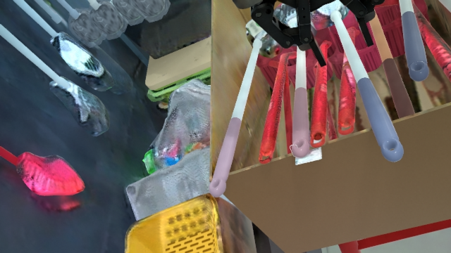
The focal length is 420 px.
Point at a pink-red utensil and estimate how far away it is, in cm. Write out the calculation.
Position in the image: (58, 180)
Edge pixels: (38, 194), (44, 156)
Span in the image = √((44 - 38)² + (194 - 156)²) = 38 px
True span ≈ 7.4 cm
Distance from the camera = focal length × true span / span in the image = 420 × 7.4 / 38 = 81.8 cm
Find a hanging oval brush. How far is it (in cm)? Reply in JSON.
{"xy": [82, 56], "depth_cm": 96.2}
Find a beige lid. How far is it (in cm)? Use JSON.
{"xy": [168, 67], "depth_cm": 129.1}
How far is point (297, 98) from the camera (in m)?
0.59
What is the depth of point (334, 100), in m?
0.88
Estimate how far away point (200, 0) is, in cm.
116.4
